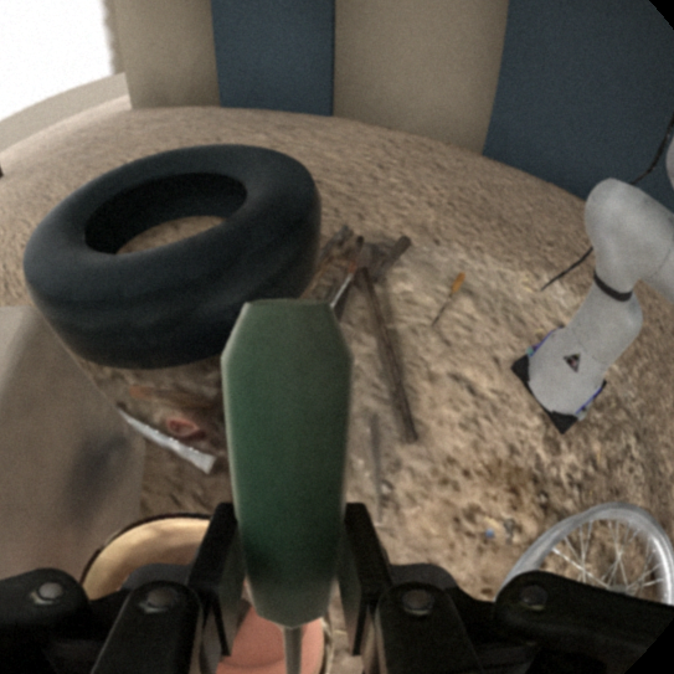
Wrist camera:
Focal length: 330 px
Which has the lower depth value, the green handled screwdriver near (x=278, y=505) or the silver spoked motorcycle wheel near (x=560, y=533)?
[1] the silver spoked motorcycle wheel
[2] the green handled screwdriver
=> 2
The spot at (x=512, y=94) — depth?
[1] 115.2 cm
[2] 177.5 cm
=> 1
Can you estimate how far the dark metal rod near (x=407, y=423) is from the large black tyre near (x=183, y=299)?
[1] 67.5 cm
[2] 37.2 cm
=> 2
